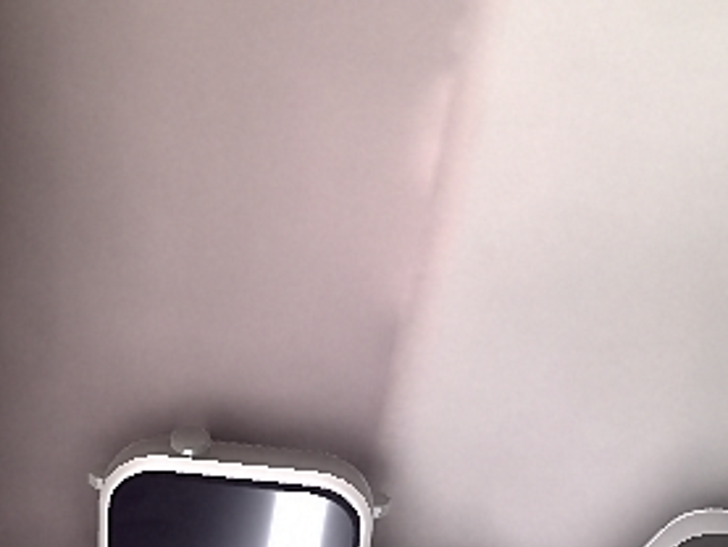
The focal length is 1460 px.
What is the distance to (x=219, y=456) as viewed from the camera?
236mm

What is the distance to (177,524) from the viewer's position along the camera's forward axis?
23.9 centimetres

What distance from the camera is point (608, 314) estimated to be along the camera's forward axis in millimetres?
231

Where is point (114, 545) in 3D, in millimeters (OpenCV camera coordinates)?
(-41, 45, 241)

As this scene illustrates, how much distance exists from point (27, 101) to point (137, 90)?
0.054 ft

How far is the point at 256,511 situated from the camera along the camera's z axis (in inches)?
9.32

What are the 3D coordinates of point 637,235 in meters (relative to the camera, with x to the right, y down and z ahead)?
(0.042, -0.006, 0.225)

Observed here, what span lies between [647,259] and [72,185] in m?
0.089

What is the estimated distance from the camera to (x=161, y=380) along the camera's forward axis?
0.241 m

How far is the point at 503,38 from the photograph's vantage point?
21.0cm

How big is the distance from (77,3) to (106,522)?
0.084m

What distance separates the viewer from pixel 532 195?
8.74 inches

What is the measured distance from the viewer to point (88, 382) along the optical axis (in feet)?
0.792

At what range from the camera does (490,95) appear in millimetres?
215

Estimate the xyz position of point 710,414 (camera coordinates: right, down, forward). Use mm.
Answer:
(57, 23, 240)

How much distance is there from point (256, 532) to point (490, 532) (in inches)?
1.66

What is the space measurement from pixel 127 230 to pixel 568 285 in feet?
0.227

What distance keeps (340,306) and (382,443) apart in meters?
0.027
